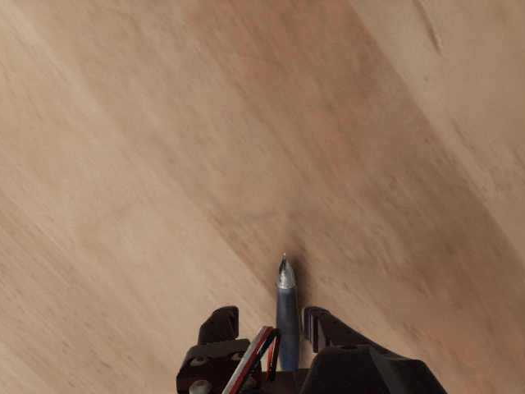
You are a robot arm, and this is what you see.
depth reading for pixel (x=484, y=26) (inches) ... 7.1
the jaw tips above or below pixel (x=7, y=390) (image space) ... above
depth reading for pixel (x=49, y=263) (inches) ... 8.5
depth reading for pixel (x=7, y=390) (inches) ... 9.2
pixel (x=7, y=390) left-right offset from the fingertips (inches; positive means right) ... -6.1
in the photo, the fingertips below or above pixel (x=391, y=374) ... above
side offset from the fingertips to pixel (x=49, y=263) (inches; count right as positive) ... -4.7
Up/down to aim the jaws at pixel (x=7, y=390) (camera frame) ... down
